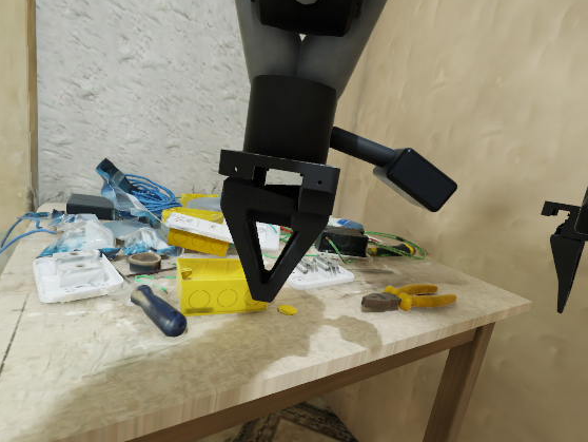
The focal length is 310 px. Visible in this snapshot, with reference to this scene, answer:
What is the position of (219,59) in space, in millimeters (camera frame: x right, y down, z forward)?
(-207, -443, 847)

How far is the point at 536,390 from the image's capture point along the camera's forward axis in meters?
0.68

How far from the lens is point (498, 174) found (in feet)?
2.45

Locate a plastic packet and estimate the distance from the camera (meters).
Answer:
[94,235], 0.465 meters

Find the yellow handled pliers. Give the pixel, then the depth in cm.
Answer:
[406,298], 44.6 cm

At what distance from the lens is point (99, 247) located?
0.46 metres

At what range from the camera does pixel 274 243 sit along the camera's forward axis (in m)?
0.63

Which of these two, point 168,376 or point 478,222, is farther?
point 478,222

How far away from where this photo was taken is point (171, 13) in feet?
2.49

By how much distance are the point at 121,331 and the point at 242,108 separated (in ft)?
2.50

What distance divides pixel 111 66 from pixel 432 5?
0.88m

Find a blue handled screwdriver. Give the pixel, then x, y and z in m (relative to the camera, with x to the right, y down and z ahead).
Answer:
[154, 310], at (-0.146, 0.093, 0.317)

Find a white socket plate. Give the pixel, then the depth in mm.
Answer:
(81,273), 358 mm

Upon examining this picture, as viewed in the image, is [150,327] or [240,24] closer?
[240,24]

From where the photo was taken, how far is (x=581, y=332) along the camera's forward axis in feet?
2.04

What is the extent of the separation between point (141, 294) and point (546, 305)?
77.8 centimetres

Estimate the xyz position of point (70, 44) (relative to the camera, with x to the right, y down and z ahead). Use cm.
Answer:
(-49.6, -38.9, 66.9)

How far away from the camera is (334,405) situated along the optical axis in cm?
120.1

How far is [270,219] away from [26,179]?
2.419ft

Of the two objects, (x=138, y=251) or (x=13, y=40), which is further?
(x=13, y=40)

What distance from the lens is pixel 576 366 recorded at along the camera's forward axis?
0.62 meters
